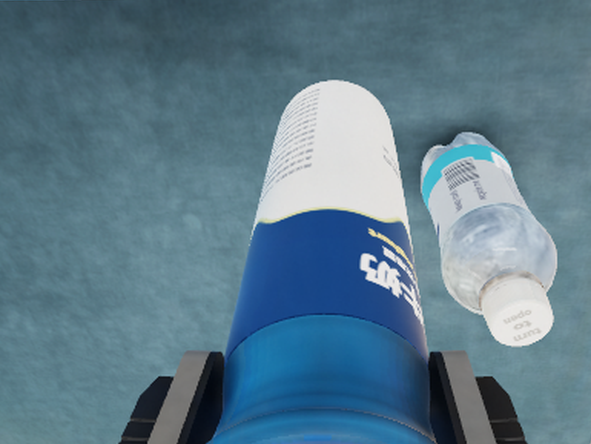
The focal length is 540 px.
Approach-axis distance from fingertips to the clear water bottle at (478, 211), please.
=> 17.0 centimetres.
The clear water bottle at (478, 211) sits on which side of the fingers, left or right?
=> Right.
